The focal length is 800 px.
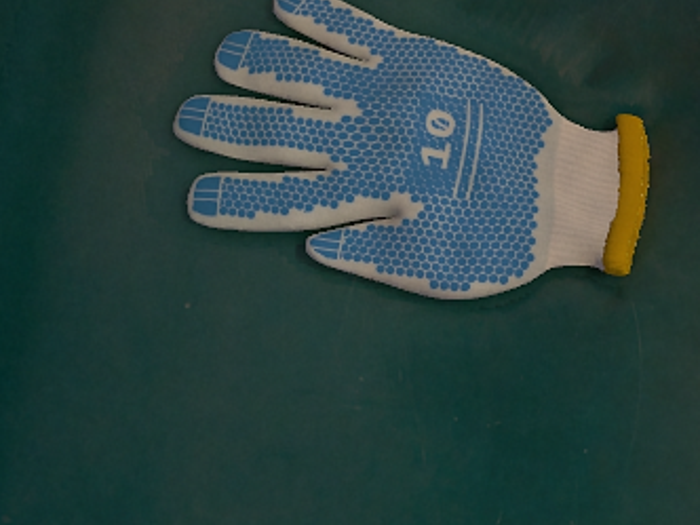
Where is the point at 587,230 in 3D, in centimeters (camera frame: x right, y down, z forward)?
(10.6, -1.4, 35.2)

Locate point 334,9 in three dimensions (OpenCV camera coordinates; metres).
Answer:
(-0.007, -0.122, 0.394)

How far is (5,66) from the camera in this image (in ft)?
1.325

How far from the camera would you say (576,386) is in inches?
13.71

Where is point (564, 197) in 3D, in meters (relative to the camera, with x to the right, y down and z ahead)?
(0.097, -0.029, 0.357)

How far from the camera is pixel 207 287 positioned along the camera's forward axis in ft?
1.217

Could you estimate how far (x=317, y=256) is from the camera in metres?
0.362

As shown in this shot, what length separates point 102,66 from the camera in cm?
40.0

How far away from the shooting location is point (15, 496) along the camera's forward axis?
35.5 cm

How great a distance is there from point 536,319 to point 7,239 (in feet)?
0.805

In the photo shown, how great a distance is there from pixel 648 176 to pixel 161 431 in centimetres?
25.0

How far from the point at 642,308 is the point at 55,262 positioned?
0.268 meters

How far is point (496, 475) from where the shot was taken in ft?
1.122

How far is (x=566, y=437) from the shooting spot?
0.344 metres

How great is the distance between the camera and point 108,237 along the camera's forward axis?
14.95 inches

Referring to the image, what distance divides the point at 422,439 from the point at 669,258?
139mm

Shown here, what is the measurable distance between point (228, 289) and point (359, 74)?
0.388 ft
